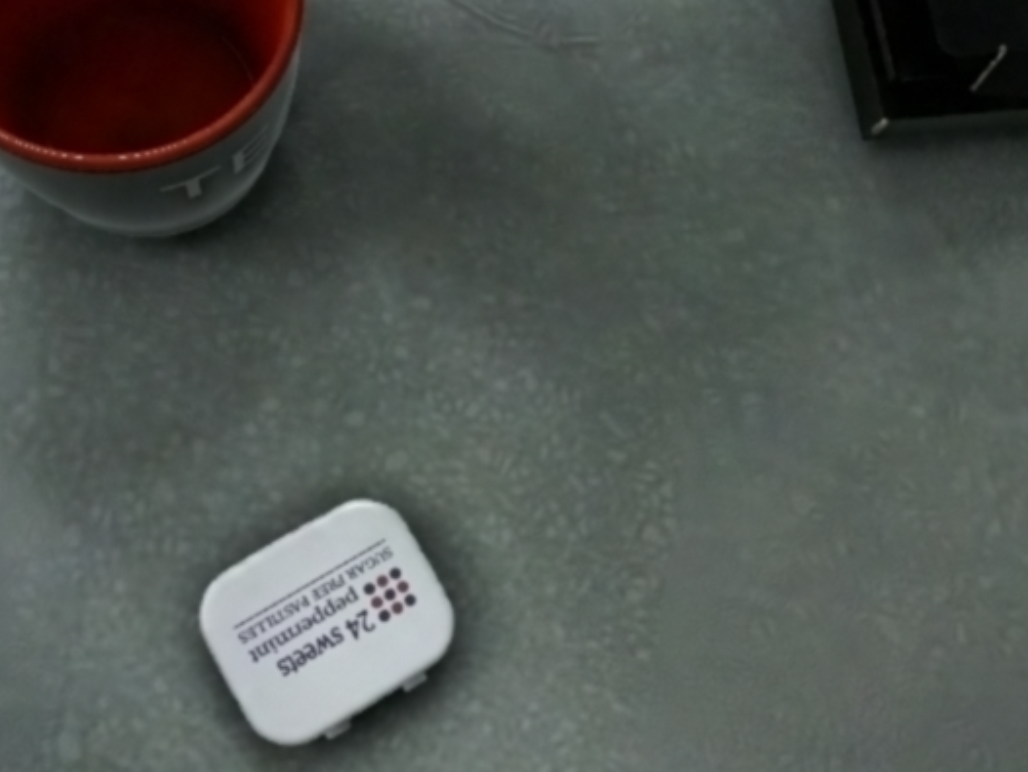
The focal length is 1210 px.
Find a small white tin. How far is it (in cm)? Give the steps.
Location: (380, 612)
Edge pixels: (228, 684), (429, 564)
Size in pixels = sqrt((429 - 228)^2 + (684 - 564)^2) = 234 px
Actual size ≈ 5.9 cm
Distance from the camera = focal length * actual size / size in pixels = 1210 * 5.9 / 234 = 30.5 cm
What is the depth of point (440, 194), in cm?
36.4
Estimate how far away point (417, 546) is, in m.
0.324
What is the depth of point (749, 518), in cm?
35.7
